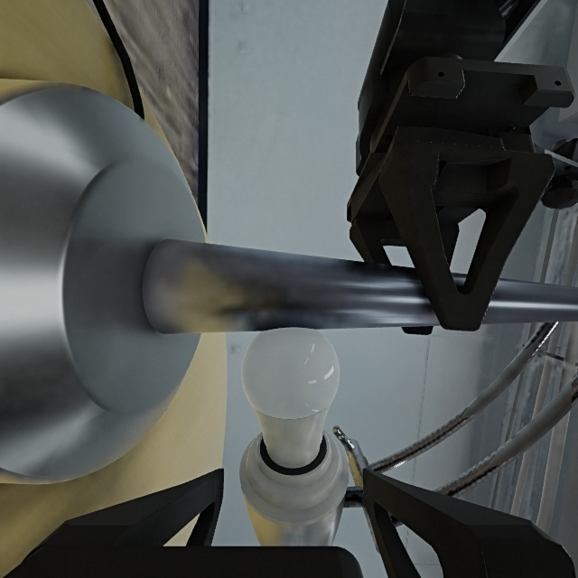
Prompt: What is the current distance between the fingertips and the spot at (219, 434)?
Response: 0.260 m

Prompt: How much lateral travel brings the tool tip in line with the spot at (192, 341)?
Response: left 0.064 m

Prompt: Along the approach vector, what's the offset from the TCP to the spot at (178, 378)?
Response: 0.007 m

Prompt: am I lined up on the spot at (178, 378) to within 0.04 m
Response: no

